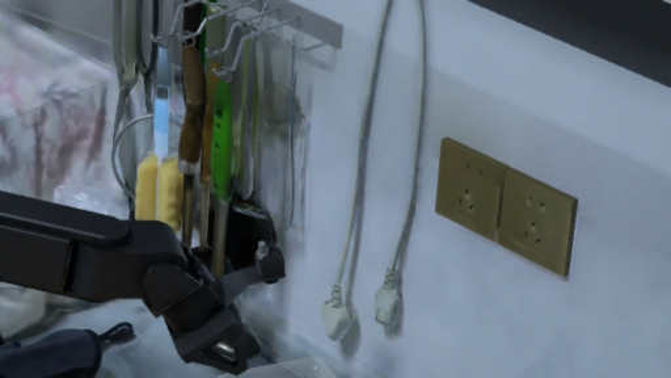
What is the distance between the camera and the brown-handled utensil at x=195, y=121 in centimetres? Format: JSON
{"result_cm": 252}
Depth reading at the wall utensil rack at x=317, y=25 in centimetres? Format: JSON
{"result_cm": 251}
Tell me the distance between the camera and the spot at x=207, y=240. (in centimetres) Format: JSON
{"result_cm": 272}
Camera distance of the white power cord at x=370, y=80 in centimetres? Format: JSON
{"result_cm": 248}
